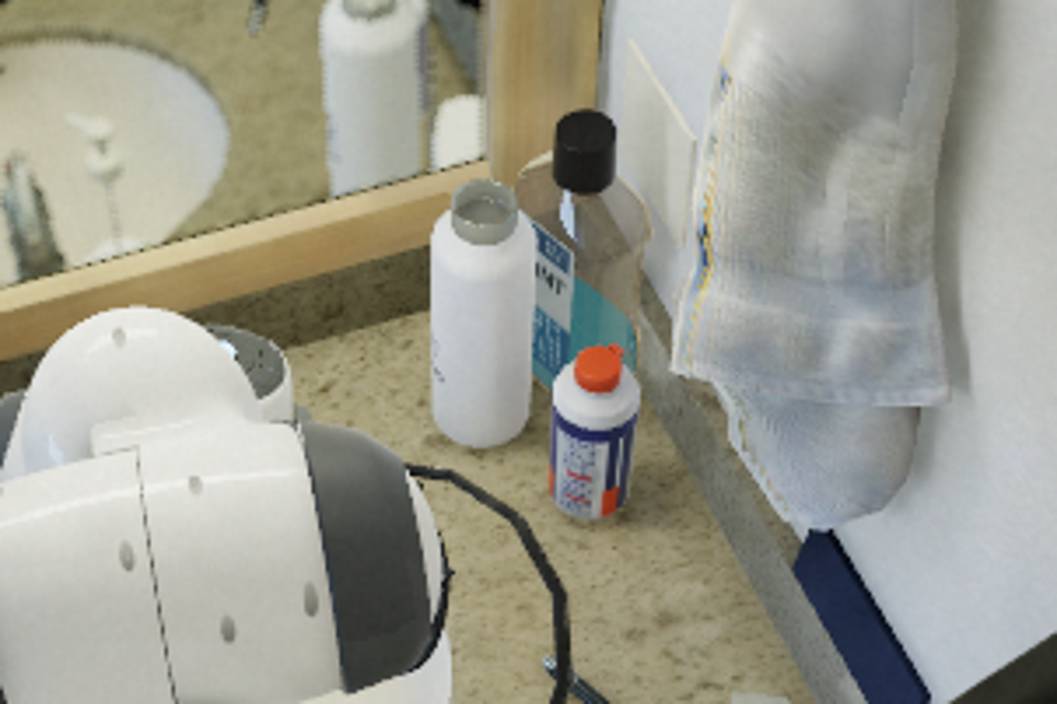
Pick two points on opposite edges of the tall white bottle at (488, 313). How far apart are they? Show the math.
Physical size ≈ 7.5 cm
Opposite edges: (431, 313), (531, 313)
Size in pixels = 531 − 431 = 100 px
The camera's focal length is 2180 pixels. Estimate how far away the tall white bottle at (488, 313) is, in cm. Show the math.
Distance from the camera = focal length × physical size ÷ size in pixels = 2180 × 7.5 ÷ 100 = 163.5 cm
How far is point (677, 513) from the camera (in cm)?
168.8
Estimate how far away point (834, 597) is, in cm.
149.4
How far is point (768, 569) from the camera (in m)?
1.594
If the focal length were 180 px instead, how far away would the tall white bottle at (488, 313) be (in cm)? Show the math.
Distance from the camera = focal length × physical size ÷ size in pixels = 180 × 7.5 ÷ 100 = 13.5 cm
